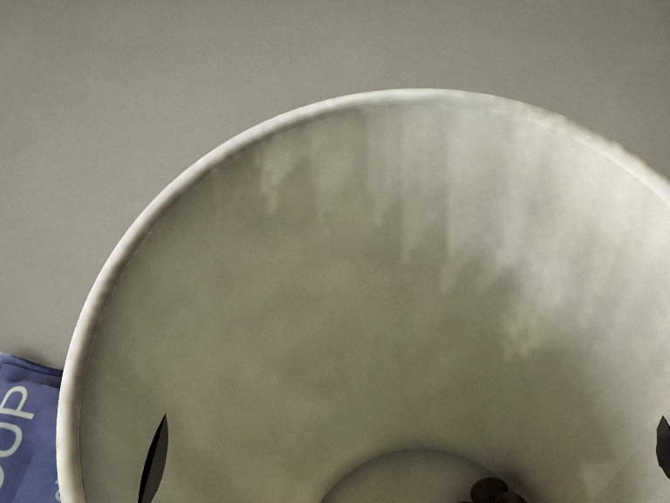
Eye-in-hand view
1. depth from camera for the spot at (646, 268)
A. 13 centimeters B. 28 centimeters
A
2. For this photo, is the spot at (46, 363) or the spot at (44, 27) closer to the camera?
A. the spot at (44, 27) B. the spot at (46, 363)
B
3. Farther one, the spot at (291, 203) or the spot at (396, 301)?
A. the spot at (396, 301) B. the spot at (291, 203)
A
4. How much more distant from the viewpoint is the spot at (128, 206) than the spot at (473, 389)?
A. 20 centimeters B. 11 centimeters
B
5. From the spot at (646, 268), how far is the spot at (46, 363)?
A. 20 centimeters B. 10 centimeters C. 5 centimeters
A
